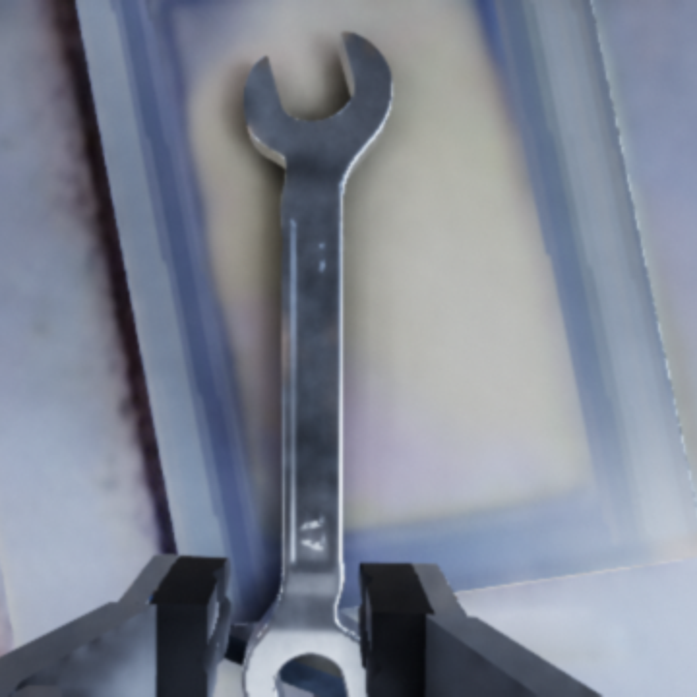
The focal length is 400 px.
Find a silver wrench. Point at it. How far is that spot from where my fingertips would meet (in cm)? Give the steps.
Where the fingertips would meet: pixel (294, 590), depth ≈ 8.1 cm
Silver wrench: pixel (320, 165), depth ≈ 10.3 cm
Ahead = object depth - fingertip depth = 10.3 - 8.1 = 2.2 cm
Right of the fingertips ≈ 0.7 cm
Down from the fingertips ≈ -9.6 cm
Distance = √(ahead² + right² + down²) = √(2.2² + 0.7² + (-9.6)²) = 9.9 cm
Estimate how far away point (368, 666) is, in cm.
6.5
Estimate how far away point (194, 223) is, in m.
0.112
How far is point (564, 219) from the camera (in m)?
0.107
